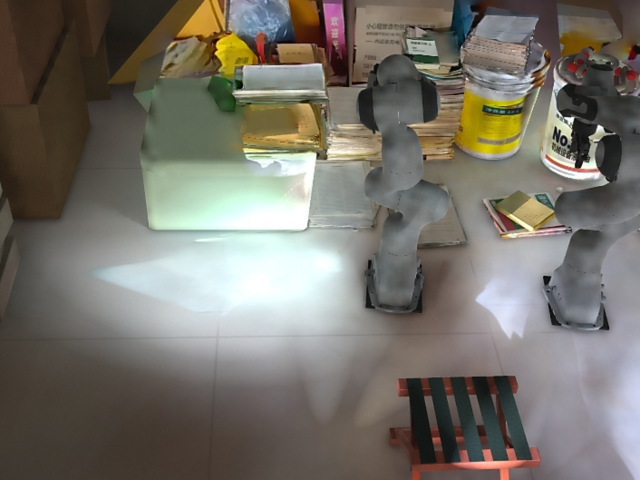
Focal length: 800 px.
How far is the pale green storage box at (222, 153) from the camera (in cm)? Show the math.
True size ≈ 53.3 cm
Endpoints: (139, 153), (316, 153)
Size in the image = 316 - 139 = 177 px
Distance from the camera = focal length · true size / size in the image = 800 · 53.3 / 177 = 240.9 cm
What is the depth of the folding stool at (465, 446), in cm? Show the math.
True size ≈ 28.9 cm
Endpoints: (402, 449), (528, 444)
Size in the image = √((528 - 402)² + (449 - 444)²) = 126 px
Distance from the camera = focal length · true size / size in the image = 800 · 28.9 / 126 = 183.5 cm
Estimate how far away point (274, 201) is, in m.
2.59
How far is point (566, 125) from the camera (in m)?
2.88
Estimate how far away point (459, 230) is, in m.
2.71
